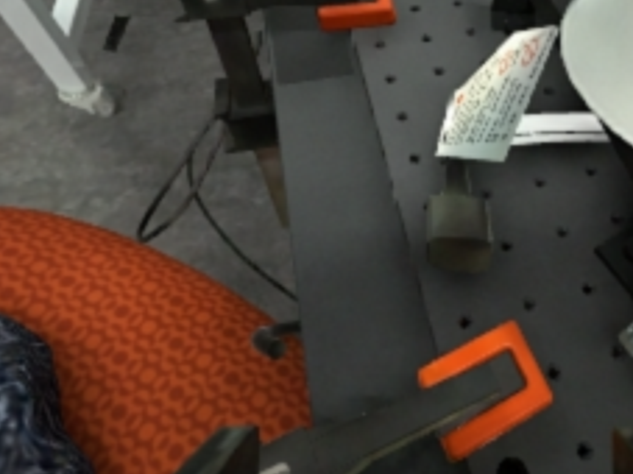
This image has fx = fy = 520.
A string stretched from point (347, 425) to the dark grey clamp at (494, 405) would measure 5.1 centimetres.
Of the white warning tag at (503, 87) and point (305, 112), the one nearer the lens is the white warning tag at (503, 87).
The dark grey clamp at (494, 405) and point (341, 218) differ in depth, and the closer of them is the dark grey clamp at (494, 405).
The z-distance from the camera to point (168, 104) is 129.3 centimetres.
